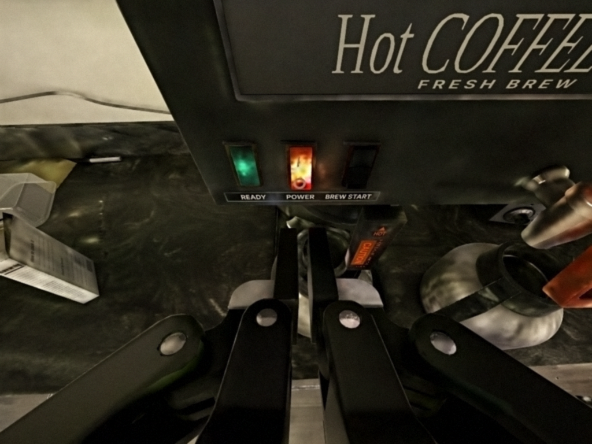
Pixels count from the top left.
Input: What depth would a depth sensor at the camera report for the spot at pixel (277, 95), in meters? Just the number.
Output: 0.079
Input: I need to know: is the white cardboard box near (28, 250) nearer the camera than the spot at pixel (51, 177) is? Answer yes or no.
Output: Yes.
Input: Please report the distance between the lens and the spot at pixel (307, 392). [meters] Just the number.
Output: 1.027
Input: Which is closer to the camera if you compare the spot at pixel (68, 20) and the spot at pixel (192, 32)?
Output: spot at pixel (192, 32)
